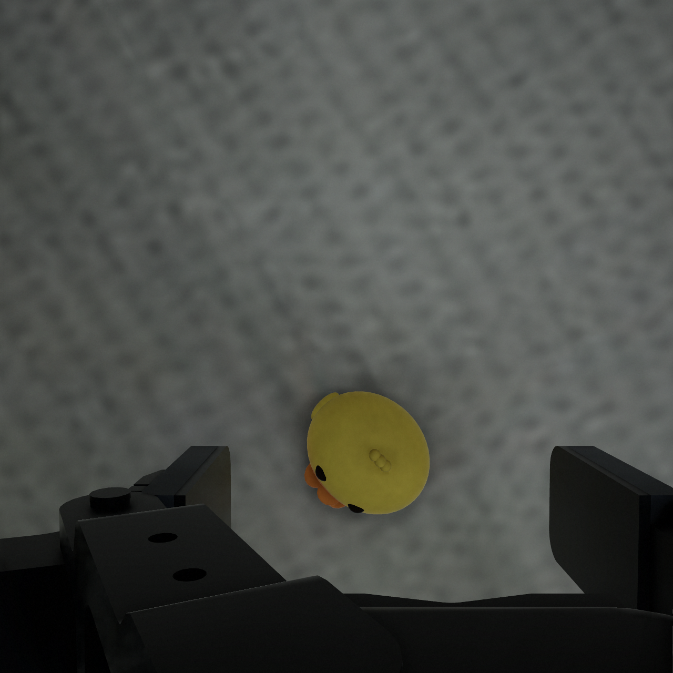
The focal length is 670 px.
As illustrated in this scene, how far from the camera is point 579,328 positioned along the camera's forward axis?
7.72 inches

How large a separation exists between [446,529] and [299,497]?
0.146 feet

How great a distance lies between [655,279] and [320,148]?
10.5 centimetres

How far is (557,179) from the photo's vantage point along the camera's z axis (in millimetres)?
194

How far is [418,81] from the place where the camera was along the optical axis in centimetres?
19.3

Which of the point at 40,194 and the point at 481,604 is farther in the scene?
the point at 40,194

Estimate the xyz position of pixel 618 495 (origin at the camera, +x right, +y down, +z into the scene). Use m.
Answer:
(0.042, 0.024, 0.099)

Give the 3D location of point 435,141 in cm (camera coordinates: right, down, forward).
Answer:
(2.9, -5.6, 19.3)

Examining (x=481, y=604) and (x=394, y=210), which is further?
(x=394, y=210)

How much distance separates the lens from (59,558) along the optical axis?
0.080 m

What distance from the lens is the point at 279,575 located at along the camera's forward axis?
0.050 meters

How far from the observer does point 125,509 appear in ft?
0.272

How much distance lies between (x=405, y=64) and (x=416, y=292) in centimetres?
6.5

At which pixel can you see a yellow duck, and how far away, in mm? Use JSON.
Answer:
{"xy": [351, 443], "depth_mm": 162}

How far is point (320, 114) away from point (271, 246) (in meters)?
0.040

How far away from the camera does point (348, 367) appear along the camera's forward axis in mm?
197

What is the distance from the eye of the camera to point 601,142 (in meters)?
0.193
